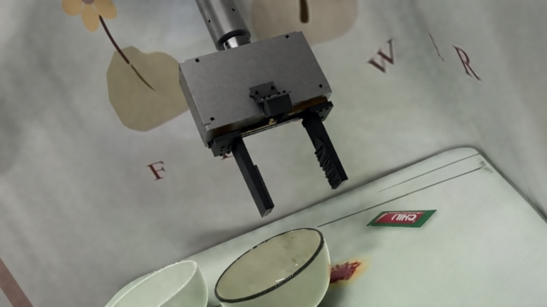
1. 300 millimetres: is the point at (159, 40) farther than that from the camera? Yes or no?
Yes.
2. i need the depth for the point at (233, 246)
Roughly 719 millimetres.
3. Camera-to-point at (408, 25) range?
Roughly 577 millimetres.
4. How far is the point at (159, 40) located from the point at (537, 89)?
Roughly 500 millimetres.
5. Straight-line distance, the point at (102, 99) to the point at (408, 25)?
Roughly 445 millimetres.
